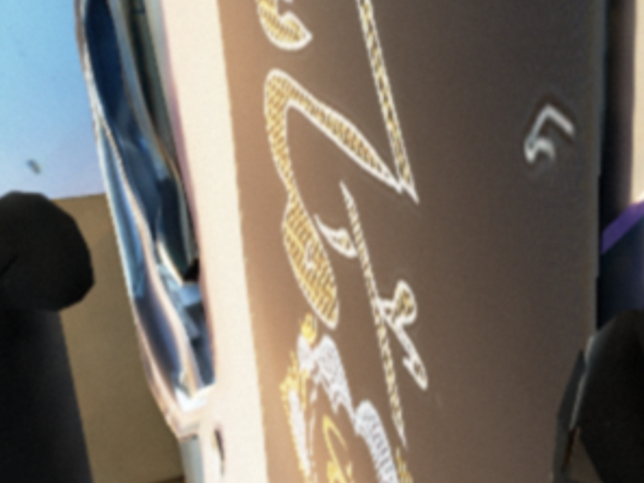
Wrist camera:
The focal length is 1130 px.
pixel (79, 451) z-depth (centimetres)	12.2
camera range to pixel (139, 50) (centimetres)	65.2
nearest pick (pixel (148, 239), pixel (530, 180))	pixel (530, 180)
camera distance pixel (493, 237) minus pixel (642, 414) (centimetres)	8.1
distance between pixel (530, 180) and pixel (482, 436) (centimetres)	6.1
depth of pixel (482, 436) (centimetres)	21.3
